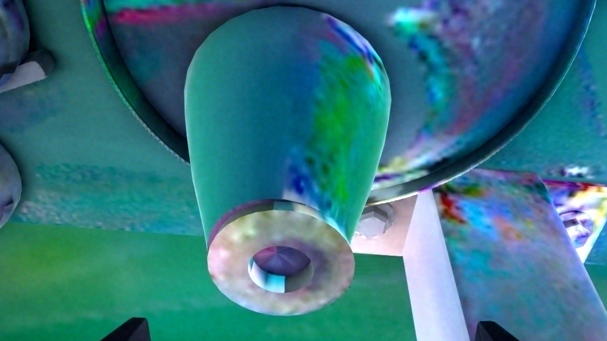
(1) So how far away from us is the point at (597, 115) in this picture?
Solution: Close to 206 millimetres.
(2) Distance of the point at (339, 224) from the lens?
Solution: It's 127 millimetres away.
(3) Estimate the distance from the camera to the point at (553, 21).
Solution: About 168 millimetres.
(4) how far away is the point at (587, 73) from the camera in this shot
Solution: The point at (587, 73) sits about 196 millimetres away.
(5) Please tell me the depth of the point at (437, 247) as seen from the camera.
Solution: 193 millimetres.
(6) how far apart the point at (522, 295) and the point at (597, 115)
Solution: Close to 75 millimetres.
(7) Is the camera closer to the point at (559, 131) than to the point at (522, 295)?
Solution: No.
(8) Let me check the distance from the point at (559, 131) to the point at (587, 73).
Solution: ~23 millimetres
